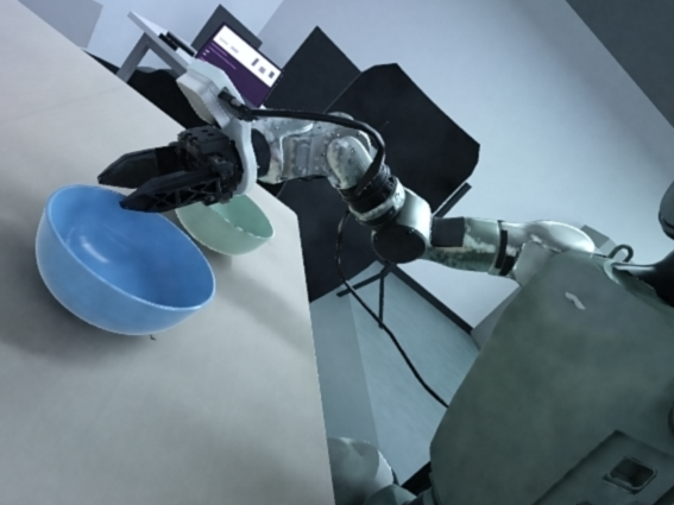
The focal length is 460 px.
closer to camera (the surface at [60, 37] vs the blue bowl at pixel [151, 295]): The blue bowl at pixel [151, 295]
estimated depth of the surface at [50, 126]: 50.7cm
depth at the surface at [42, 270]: 29.5cm
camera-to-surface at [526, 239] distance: 53.7cm
